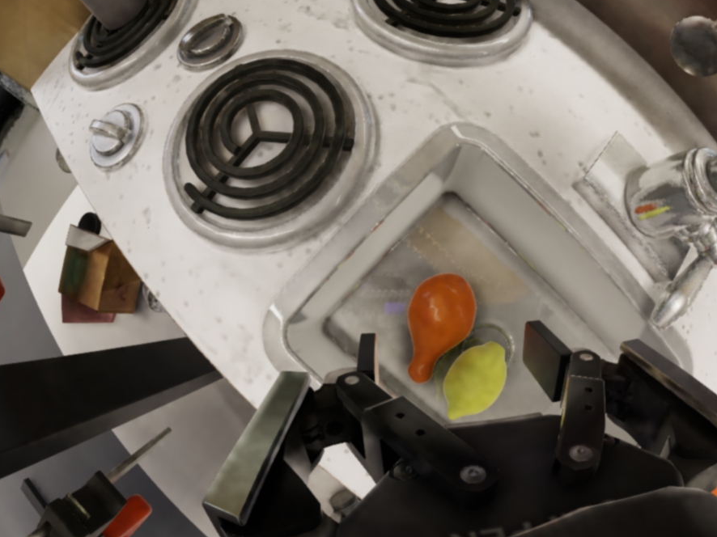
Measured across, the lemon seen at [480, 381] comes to 43 mm.
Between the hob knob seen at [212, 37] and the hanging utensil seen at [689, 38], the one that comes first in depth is the hanging utensil.
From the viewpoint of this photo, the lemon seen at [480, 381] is 222 mm away.
